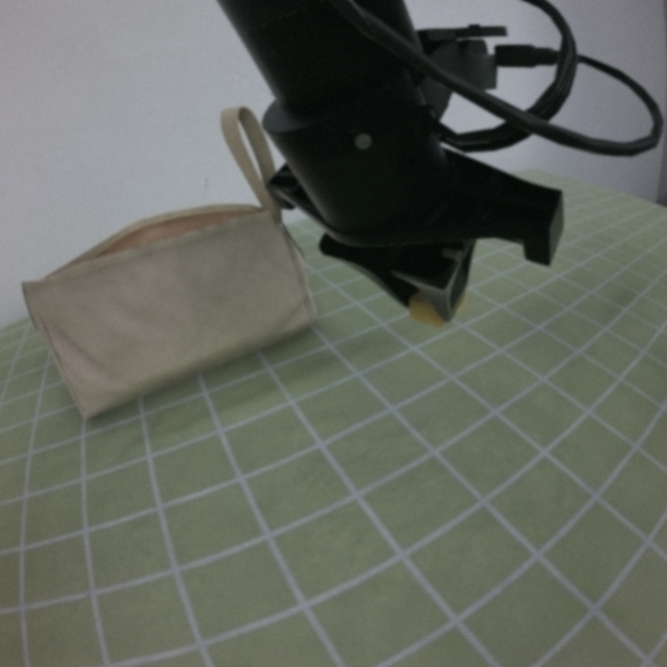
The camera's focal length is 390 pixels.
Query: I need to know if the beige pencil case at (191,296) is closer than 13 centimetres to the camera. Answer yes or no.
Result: No.
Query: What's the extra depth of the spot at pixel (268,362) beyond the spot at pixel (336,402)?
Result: 3.9 centimetres.
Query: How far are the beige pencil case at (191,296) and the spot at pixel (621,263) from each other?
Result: 44.6 centimetres.
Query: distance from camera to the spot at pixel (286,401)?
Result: 24.0 centimetres.
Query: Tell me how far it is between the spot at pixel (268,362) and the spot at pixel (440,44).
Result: 22.6 centimetres.
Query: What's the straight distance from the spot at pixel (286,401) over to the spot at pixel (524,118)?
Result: 20.6 centimetres.
